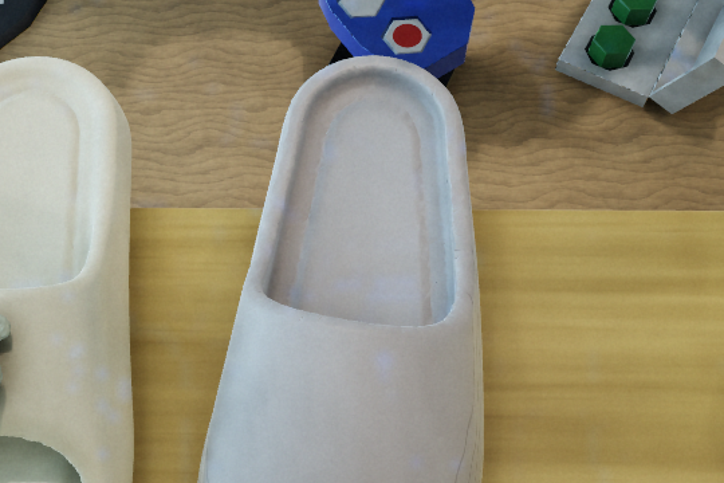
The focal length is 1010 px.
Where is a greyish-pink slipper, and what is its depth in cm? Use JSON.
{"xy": [380, 419], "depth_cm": 35.4}
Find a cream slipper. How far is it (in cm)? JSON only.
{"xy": [8, 353], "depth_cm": 36.2}
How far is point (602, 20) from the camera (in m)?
0.609
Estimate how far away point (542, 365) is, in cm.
43.1
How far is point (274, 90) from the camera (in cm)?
60.8
